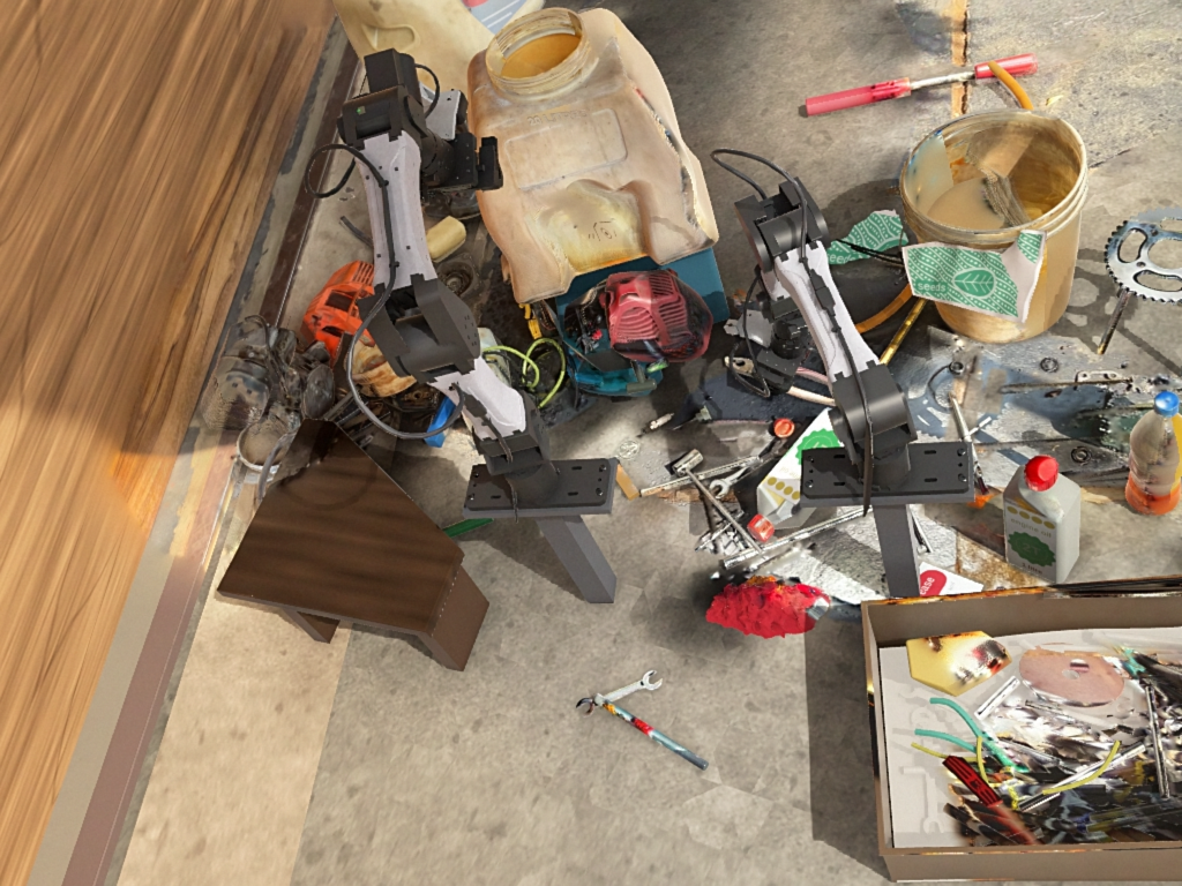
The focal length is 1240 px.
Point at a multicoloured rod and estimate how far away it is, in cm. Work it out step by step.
Pixel: (655, 735)
Edges: (594, 696), (707, 767)
Size in the image = sqrt((707 - 594)^2 + (767 - 696)^2) = 133 px
True size: about 19.9 cm
Distance = focal length * true size / size in the image = 1240 * 19.9 / 133 = 185.5 cm
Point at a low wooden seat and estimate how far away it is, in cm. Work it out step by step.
Pixel: (401, 561)
Edges: (262, 500), (485, 612)
Size in the image = sqrt((485 - 262)^2 + (612 - 500)^2) = 250 px
True size: about 40.8 cm
Distance = focal length * true size / size in the image = 1240 * 40.8 / 250 = 202.4 cm
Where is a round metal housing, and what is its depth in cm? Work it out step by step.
Pixel: (262, 432)
Edges: (244, 463), (269, 420)
Size in the image = sqrt((269 - 244)^2 + (463 - 420)^2) = 50 px
True size: about 9.1 cm
Distance = focal length * true size / size in the image = 1240 * 9.1 / 50 = 225.7 cm
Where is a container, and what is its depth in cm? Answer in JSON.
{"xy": [566, 79], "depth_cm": 171.6}
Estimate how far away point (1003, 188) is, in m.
1.965
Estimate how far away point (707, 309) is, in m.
2.026
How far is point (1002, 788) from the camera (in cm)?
158.1
